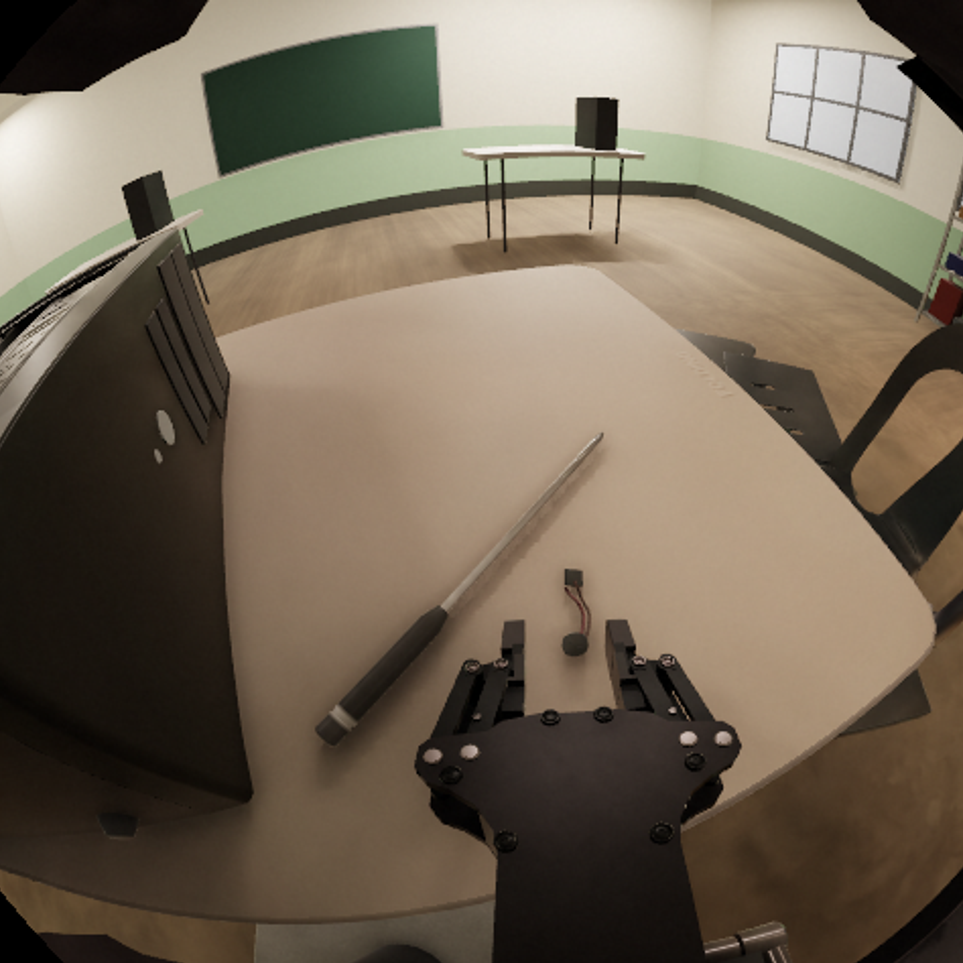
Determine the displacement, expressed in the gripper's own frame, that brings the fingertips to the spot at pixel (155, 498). The hand-frame displacement from the fingertips to the spot at pixel (155, 498) is 19.9 cm left, 5.2 cm up and 1.4 cm forward.
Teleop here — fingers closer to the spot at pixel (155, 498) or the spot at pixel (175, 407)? That would be the spot at pixel (155, 498).
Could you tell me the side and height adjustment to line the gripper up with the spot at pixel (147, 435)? The move is 21.3 cm left and 8.0 cm up.
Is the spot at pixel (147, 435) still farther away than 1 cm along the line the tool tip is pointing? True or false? true
